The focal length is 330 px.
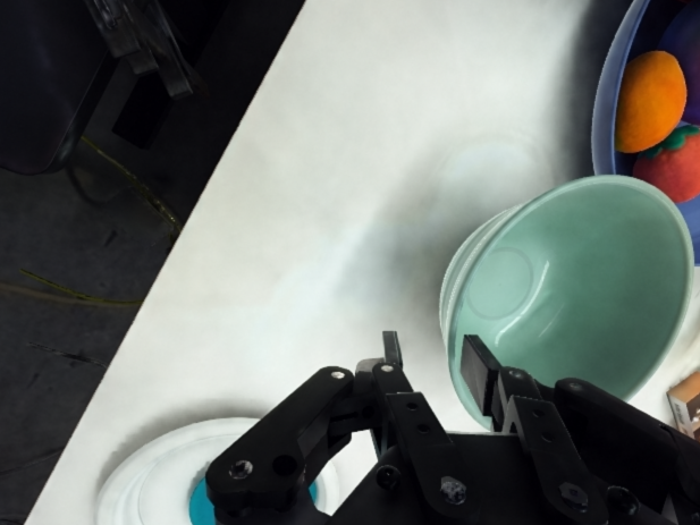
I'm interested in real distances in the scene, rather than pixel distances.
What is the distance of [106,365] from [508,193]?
45.44 inches

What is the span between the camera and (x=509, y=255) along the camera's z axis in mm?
255

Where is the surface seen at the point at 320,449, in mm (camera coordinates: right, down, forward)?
(-9, 61, 105)

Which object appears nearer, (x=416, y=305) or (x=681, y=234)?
(x=681, y=234)

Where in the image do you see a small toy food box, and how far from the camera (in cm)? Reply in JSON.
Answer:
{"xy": [691, 413], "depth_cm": 34.0}

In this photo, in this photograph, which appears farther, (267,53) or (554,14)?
(267,53)

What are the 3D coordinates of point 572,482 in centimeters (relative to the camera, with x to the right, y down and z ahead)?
(4.9, 4.8, 6.8)

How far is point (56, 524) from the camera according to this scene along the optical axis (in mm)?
249

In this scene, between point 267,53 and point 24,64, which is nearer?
point 24,64

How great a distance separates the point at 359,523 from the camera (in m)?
0.065

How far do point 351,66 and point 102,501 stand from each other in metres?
0.336

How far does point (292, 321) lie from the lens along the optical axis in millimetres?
246

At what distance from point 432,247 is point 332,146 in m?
0.103

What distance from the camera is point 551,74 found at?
0.240 meters

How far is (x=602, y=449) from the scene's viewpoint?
97mm

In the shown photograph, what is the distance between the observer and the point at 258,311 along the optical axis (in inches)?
9.44

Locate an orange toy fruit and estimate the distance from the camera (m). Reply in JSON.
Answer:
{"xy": [652, 79], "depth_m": 0.202}

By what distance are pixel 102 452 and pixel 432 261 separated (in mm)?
281

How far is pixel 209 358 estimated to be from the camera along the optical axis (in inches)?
9.49
